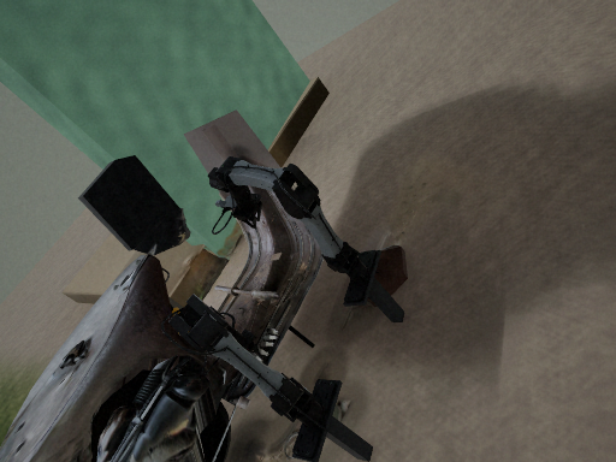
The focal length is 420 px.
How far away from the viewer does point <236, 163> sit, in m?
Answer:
approx. 1.215 meters
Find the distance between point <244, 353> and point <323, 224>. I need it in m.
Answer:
approx. 0.416 meters
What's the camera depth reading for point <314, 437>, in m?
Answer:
approx. 1.061 meters
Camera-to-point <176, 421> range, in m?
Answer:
approx. 1.166 meters
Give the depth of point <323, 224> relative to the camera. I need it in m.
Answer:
approx. 1.207 meters
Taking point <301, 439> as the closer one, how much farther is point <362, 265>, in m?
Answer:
approx. 0.255 meters
